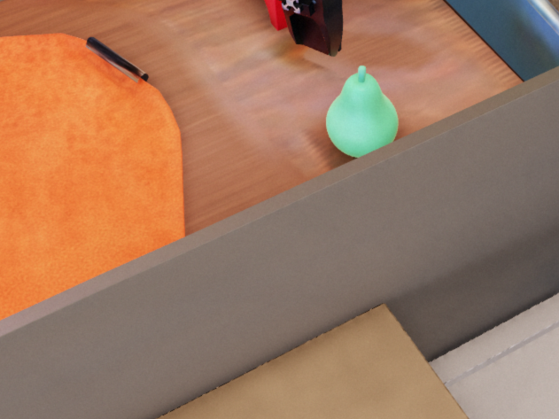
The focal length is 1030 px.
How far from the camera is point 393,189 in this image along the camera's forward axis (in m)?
0.404

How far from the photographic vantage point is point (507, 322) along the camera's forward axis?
0.638m

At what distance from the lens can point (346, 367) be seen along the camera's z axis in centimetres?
48.2

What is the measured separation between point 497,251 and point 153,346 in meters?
0.204

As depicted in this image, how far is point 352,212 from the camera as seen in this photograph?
15.83 inches

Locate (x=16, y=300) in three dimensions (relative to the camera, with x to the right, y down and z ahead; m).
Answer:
(-0.138, 0.048, 0.548)

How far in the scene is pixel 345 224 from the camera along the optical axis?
408mm

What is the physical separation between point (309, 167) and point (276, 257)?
197mm

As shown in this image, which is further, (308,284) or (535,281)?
(535,281)

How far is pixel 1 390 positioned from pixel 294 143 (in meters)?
0.275

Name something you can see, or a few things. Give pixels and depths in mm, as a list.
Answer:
- cardboard panel (359, 244): 431 mm
- green pear (356, 135): 572 mm

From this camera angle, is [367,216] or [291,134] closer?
[367,216]

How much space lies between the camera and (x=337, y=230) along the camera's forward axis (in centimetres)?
40.9

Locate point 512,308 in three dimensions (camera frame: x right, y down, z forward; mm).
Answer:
(145, 62, 631)

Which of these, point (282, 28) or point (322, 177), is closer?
point (322, 177)

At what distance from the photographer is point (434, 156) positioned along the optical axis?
0.399 metres

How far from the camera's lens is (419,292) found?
51.9cm

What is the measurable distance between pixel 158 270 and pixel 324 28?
0.185 meters
